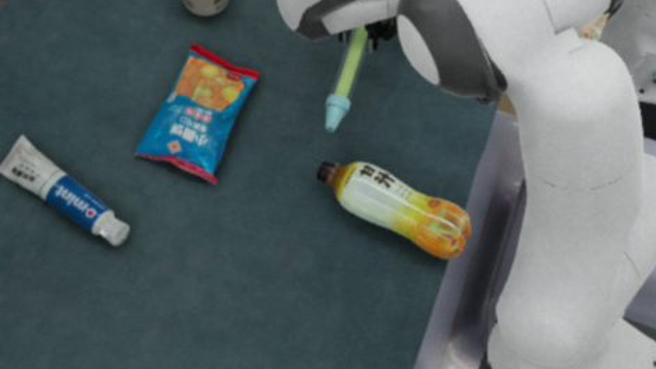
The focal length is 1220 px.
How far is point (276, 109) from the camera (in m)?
1.69
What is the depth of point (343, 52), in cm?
174.2
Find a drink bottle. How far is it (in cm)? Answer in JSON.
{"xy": [419, 213], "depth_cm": 156.4}
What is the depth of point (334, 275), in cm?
158.4
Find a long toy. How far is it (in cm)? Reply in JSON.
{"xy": [340, 89], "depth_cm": 163.0}
